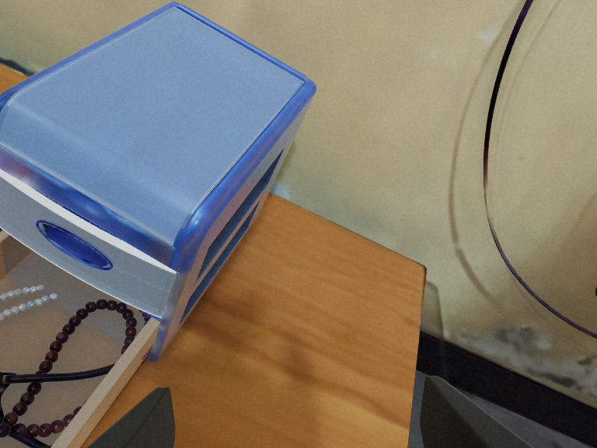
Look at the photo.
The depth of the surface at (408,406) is 40.9 cm.
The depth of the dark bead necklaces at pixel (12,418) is 28.9 cm.
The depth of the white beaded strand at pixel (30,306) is 33.8 cm.
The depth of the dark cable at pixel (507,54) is 36.8 cm.
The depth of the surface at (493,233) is 47.4 cm.
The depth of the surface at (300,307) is 43.2 cm.
